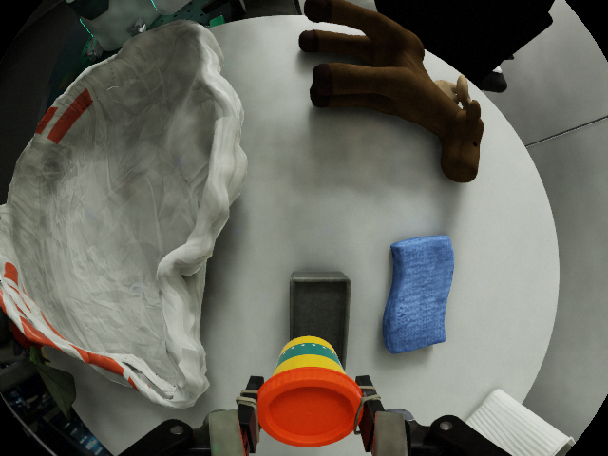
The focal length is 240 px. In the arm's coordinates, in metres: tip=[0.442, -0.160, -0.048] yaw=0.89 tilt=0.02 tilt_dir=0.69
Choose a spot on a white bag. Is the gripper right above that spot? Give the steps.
White bag: at (66, 251)
Spot straight below the gripper: (307, 364)
Gap right in the image ~ -0.318 m
Gap up in the image ~ 0.058 m
Image right, in the arm's axes = (cos(yaw), sin(yaw)) = (cos(0.89), sin(0.89)) = (0.629, 0.777)
Image up, in the arm's axes = (-sin(yaw), cos(yaw)) = (-0.777, 0.629)
Move = gap right * image right + gap up * image up = -0.318 * (0.629, 0.777) + 0.058 * (-0.777, 0.629) = (-0.245, -0.211) m
Goal = tip + move = (0.442, -0.160) + (-0.245, -0.211) = (0.197, -0.371) m
Distance to move = sqrt((-0.245)**2 + (-0.211)**2) = 0.323 m
Lined up (within 0.02 m)? 0.323 >= 0.02, so no
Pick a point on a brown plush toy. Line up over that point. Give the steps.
Brown plush toy: at (426, 106)
Spot straight below the gripper: (307, 364)
Gap right in the image ~ 0.106 m
Gap up in the image ~ 0.193 m
Image right, in the arm's axes = (cos(yaw), sin(yaw)) = (cos(0.89), sin(0.89)) = (0.629, 0.777)
Image up, in the arm's axes = (-sin(yaw), cos(yaw)) = (-0.777, 0.629)
Move = gap right * image right + gap up * image up = 0.106 * (0.629, 0.777) + 0.193 * (-0.777, 0.629) = (-0.083, 0.204) m
Goal = tip + move = (0.442, -0.160) + (-0.083, 0.204) = (0.359, 0.044) m
Distance to move = sqrt((-0.083)**2 + 0.204**2) = 0.220 m
Lined up to begin with (within 0.02 m)? 0.220 >= 0.02, so no
